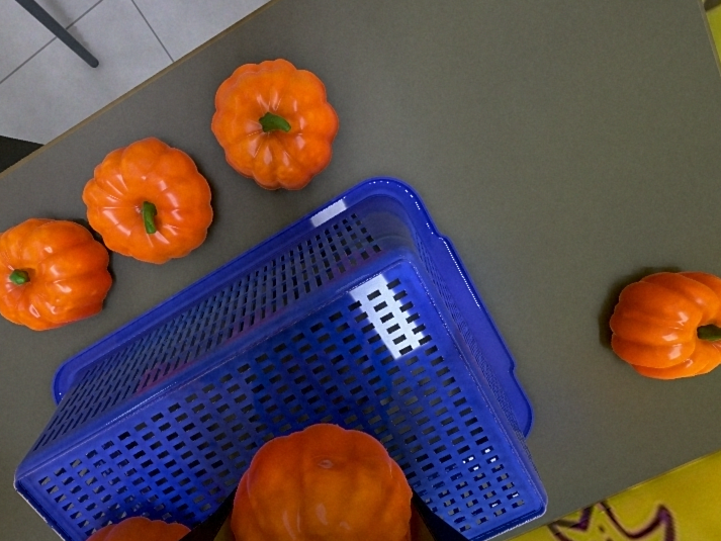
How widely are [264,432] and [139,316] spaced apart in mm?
155

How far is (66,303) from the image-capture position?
0.727 feet

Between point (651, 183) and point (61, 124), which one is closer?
point (651, 183)

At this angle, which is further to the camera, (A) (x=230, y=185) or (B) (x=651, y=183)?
(B) (x=651, y=183)

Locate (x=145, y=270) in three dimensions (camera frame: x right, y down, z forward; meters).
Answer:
(-0.172, 0.000, 0.263)

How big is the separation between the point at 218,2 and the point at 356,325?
103.7cm

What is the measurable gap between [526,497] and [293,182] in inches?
9.55

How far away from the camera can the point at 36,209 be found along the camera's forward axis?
245mm

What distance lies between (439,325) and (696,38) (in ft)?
0.926

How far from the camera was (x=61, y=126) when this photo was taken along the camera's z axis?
2.859 feet

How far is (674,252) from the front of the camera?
12.23 inches

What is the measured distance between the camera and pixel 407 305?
29.4cm

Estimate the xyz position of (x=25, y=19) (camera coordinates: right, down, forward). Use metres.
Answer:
(-0.846, -0.630, 0.819)

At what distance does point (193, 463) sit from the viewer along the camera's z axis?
29.9 centimetres

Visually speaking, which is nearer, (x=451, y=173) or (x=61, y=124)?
(x=451, y=173)

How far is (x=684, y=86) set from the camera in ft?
0.938

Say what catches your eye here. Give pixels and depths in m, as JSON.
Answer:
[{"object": "orange pumpkin", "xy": [294, 501], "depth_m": 0.134}, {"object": "blue plastic basket", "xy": [395, 227], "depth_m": 0.220}]

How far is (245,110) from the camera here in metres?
0.209
